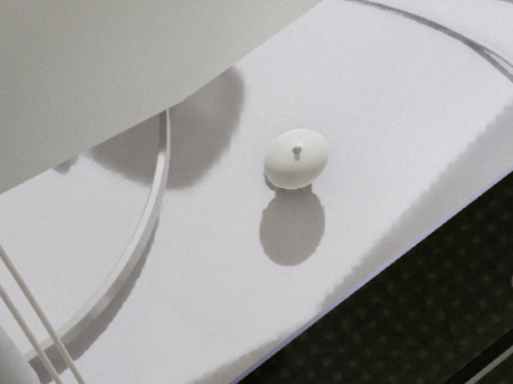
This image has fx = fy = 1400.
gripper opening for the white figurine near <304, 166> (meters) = 0.051
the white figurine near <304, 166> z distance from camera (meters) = 1.007
